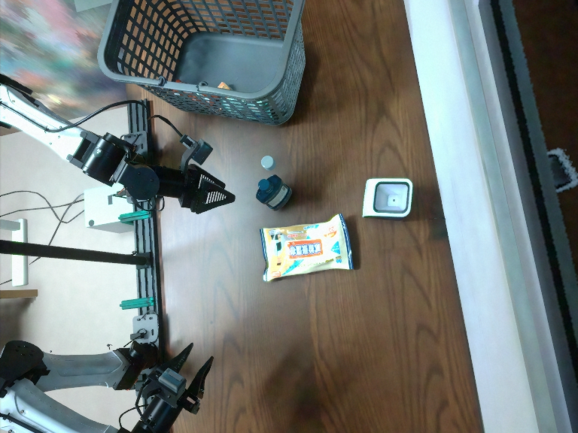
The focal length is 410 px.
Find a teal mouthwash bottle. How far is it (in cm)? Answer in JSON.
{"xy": [272, 196], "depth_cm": 93.2}
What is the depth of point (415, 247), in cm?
96.6
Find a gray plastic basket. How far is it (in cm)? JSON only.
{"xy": [243, 68], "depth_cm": 110.5}
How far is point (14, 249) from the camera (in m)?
0.704
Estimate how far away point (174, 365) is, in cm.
76.4
